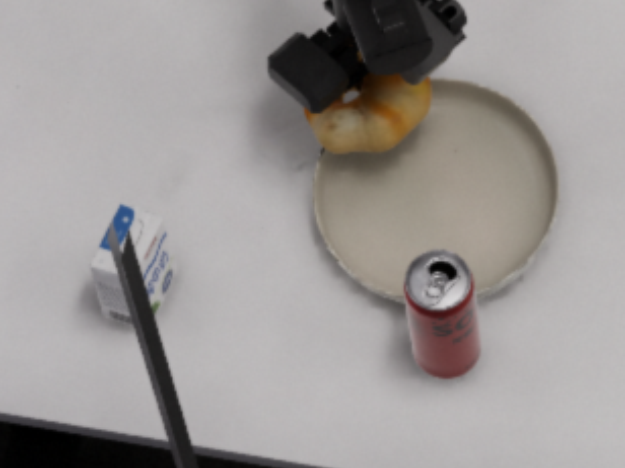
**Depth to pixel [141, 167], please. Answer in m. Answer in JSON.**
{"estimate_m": 4.54}

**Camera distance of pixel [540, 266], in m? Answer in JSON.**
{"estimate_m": 4.47}

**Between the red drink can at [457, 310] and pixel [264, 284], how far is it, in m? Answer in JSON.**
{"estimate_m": 0.23}

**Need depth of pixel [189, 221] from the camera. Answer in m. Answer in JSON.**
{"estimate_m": 4.52}

